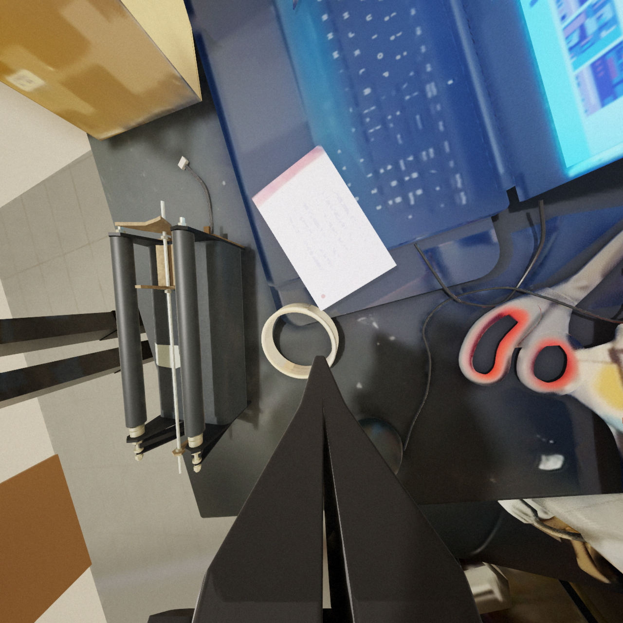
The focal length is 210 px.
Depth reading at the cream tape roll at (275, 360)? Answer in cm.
25.2 cm
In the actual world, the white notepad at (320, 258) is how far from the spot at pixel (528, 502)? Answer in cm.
55.2 cm
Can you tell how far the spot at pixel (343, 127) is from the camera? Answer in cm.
20.4 cm
